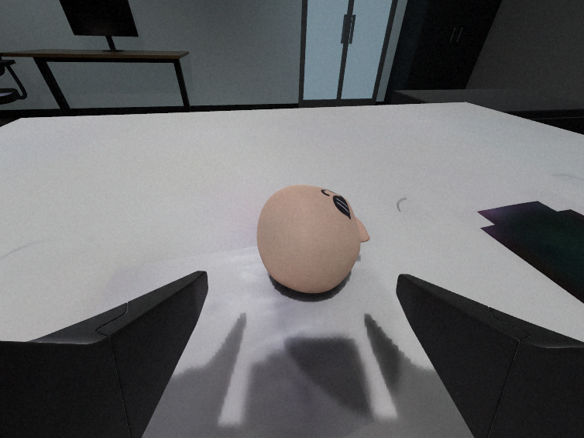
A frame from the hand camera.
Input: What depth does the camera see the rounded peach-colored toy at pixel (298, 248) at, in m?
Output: 0.15 metres
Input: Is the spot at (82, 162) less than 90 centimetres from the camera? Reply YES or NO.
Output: YES
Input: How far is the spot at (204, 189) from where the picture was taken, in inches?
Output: 13 inches
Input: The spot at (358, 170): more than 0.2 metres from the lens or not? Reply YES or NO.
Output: YES
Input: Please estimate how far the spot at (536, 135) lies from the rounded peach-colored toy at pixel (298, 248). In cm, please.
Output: 72 centimetres
